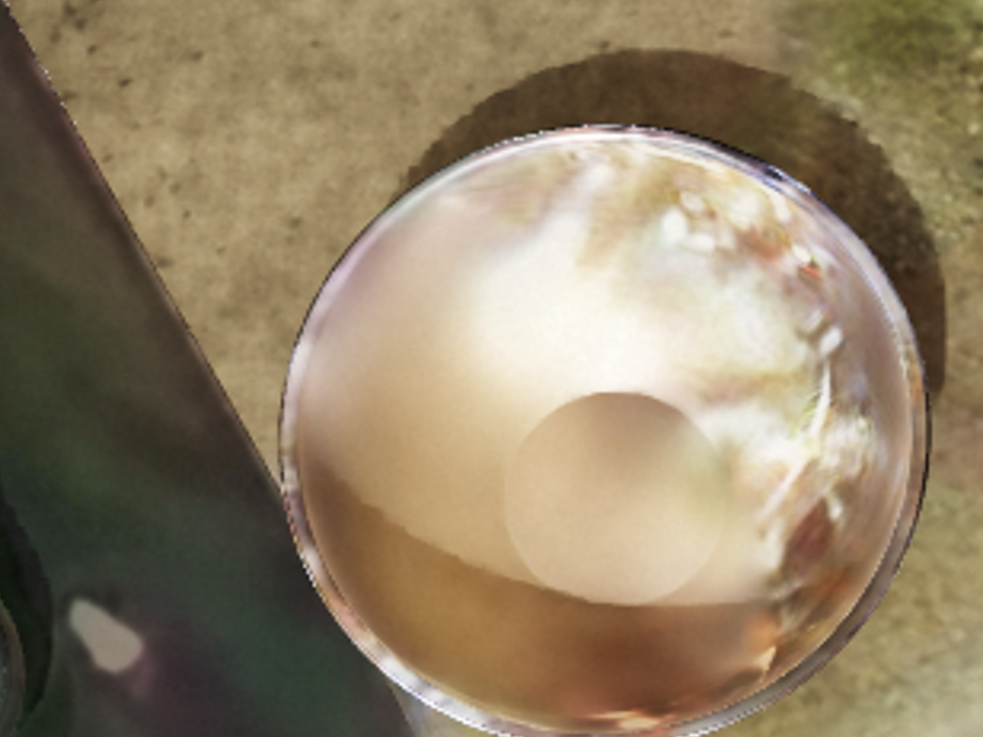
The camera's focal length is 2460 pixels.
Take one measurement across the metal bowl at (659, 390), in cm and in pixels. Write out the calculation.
Real size ≈ 12.6 cm
Edges: (277, 438), (931, 438)
Size in pixels = 931 - 277 = 654 px
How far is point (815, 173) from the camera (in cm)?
54.2
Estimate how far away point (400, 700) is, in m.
0.524
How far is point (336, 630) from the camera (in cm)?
52.9
